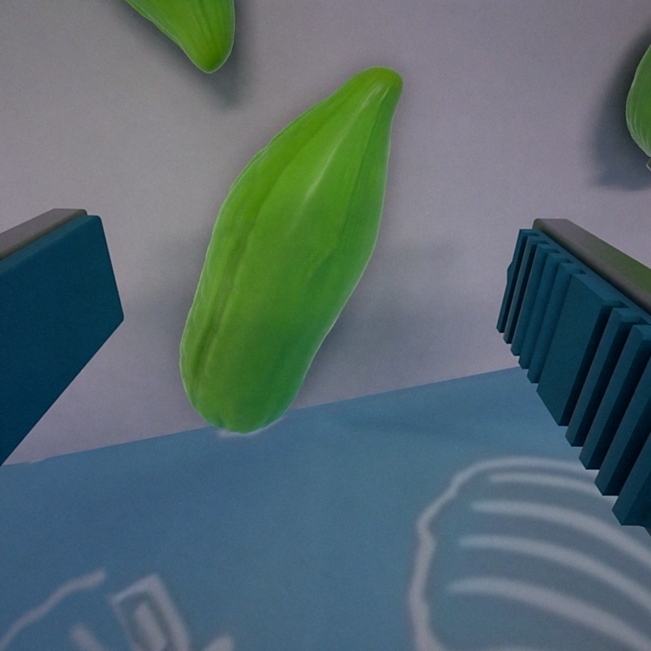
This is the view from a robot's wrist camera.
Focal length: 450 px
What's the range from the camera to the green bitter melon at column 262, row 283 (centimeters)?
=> Roughly 12.6 centimeters.
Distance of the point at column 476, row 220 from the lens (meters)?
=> Roughly 0.166 meters.
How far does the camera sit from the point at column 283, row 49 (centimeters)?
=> Roughly 14.1 centimeters.
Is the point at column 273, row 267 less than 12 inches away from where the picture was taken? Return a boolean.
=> True
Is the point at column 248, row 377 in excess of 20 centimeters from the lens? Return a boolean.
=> False
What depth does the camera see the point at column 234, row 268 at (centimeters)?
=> Roughly 12.9 centimeters.
